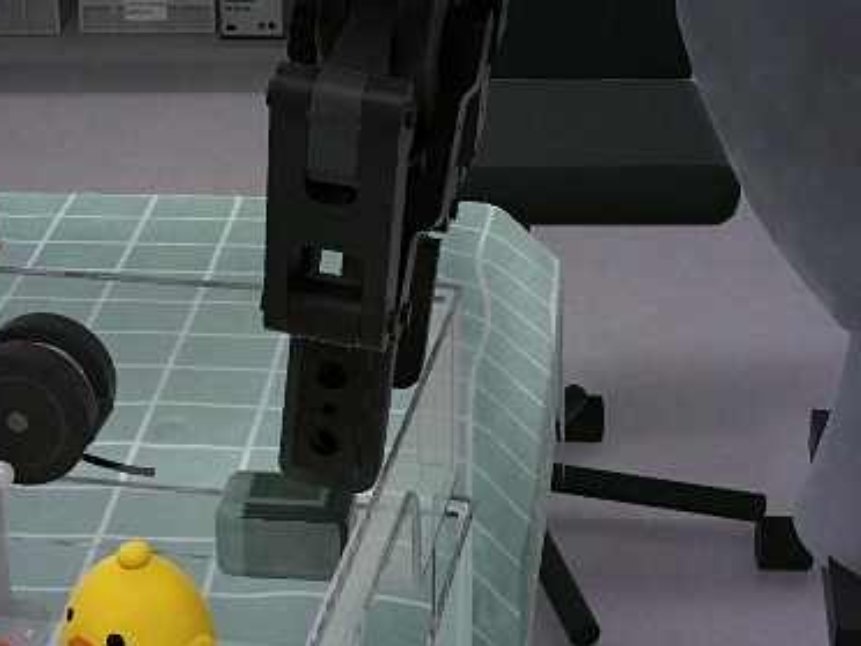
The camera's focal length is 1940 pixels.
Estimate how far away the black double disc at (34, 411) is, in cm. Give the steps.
Real size: about 4.5 cm
Edge pixels: (26, 315), (40, 483)
Size in pixels = sqrt((40 - 26)^2 + (483 - 315)^2) = 169 px
Depth = focal length * real size / size in pixels = 1940 * 4.5 / 169 = 51.7 cm
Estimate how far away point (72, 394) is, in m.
0.494
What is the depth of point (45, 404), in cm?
49.6
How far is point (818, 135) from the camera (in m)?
0.149
